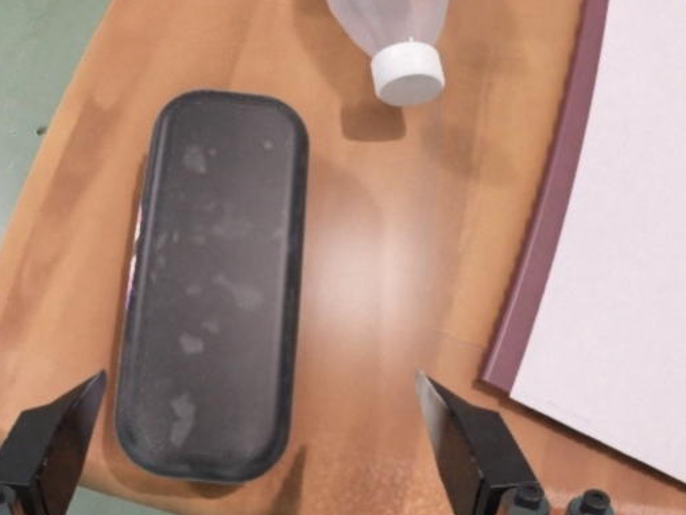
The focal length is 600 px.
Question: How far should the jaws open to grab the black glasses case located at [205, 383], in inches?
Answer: Maybe 2.4 in.

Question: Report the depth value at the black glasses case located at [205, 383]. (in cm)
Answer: Around 20.0 cm.

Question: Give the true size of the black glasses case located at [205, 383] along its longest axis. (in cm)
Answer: close to 14.5 cm

